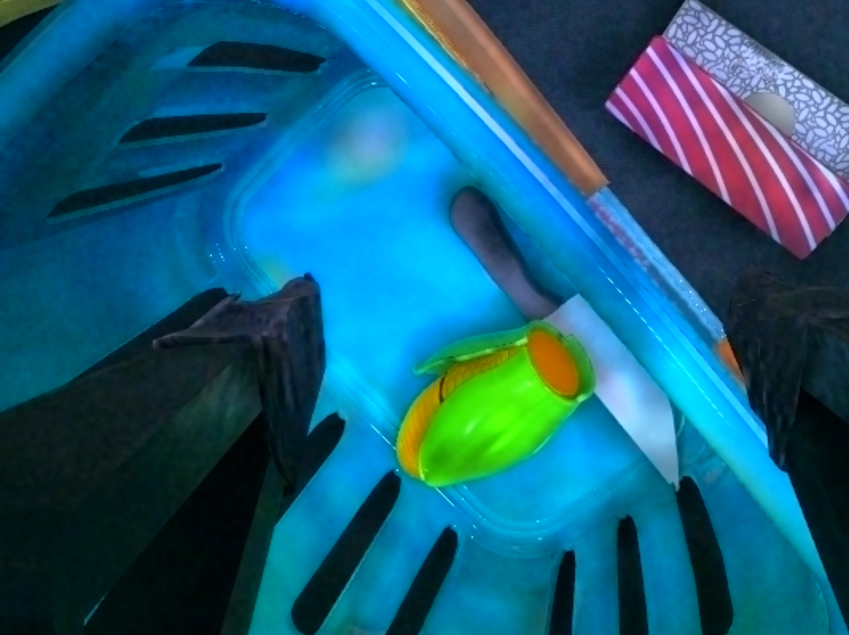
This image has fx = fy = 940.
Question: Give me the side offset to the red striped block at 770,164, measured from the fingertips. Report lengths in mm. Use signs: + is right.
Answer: 76

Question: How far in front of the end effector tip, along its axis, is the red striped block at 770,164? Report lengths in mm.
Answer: 121

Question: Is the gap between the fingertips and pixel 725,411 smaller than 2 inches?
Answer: No

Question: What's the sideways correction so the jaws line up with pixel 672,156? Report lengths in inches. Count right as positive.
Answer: 1.9

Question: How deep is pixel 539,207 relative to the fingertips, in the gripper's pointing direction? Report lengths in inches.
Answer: 1.5

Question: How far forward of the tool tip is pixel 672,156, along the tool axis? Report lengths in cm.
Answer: 12.7

